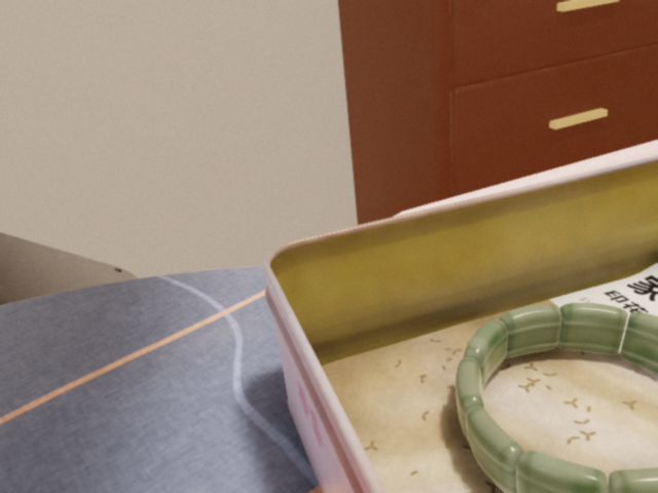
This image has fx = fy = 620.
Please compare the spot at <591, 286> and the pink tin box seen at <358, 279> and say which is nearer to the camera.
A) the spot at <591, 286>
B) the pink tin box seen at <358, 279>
B) the pink tin box seen at <358, 279>
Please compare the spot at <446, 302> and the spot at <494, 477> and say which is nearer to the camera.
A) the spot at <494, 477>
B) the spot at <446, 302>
A) the spot at <494, 477>
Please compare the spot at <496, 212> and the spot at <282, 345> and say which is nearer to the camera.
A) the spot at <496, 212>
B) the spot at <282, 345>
B) the spot at <282, 345>
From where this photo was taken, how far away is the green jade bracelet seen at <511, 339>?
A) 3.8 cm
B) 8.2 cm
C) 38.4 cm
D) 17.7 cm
D) 17.7 cm
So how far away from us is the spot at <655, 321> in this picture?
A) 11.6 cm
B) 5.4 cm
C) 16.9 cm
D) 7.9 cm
C) 16.9 cm
